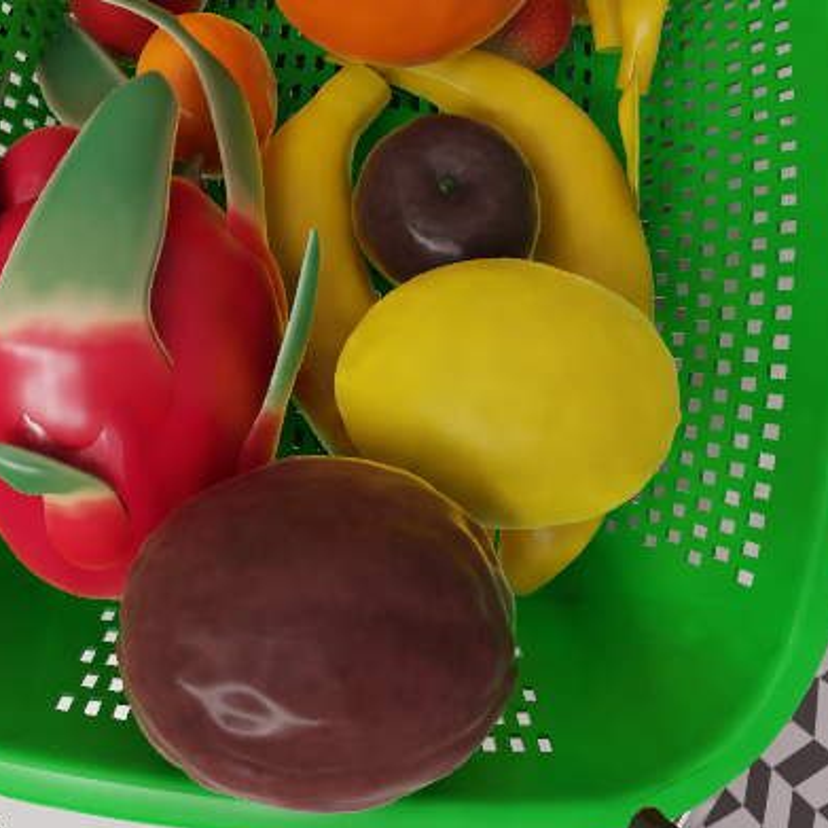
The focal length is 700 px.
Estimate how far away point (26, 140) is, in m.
0.135
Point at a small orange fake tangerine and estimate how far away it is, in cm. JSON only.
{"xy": [240, 47], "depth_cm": 16.1}
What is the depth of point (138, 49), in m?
0.177
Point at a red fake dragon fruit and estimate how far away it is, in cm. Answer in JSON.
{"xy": [166, 301], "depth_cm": 13.3}
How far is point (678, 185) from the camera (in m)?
0.185
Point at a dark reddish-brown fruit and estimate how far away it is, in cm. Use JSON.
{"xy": [295, 589], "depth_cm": 10.9}
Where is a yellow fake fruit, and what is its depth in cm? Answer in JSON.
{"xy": [481, 394], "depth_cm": 13.4}
